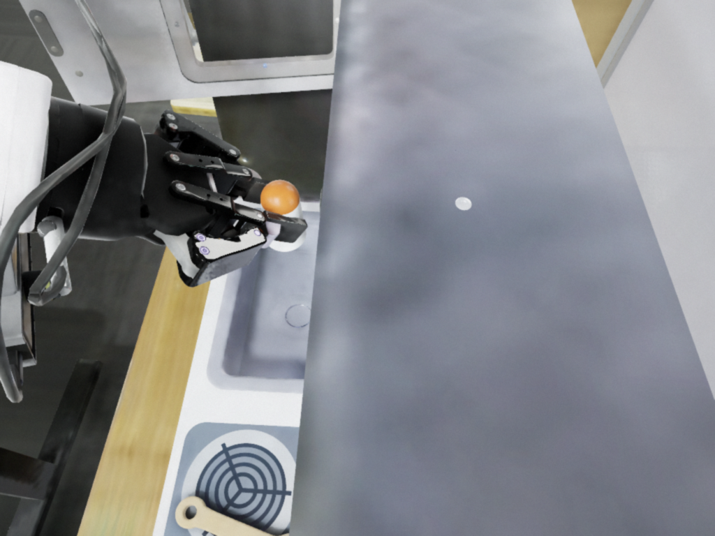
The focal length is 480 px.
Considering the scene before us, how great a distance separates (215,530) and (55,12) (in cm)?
47.3

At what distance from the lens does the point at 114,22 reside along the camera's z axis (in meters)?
0.397

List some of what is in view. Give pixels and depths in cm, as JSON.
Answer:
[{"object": "white bottle", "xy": [285, 201], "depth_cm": 34.3}]

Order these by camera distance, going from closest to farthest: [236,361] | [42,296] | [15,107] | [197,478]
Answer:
[15,107] < [42,296] < [197,478] < [236,361]

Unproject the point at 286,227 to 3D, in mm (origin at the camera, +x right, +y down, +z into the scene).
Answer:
(-53, -30, 353)

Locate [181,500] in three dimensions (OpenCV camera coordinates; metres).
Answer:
(-0.175, 0.232, 0.474)

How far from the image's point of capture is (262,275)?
68.8 cm

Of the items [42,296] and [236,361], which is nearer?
[42,296]

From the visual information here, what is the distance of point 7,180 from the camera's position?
181 millimetres

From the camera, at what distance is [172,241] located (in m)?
0.283

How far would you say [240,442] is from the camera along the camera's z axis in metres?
0.505

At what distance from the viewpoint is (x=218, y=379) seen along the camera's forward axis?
0.537 meters

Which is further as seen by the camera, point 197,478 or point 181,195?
point 197,478

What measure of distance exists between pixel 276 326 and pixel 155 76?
0.339 metres

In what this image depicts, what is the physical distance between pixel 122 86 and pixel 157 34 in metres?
0.191

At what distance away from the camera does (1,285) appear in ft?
0.597

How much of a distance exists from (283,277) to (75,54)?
367 mm

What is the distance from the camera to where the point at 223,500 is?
476 mm
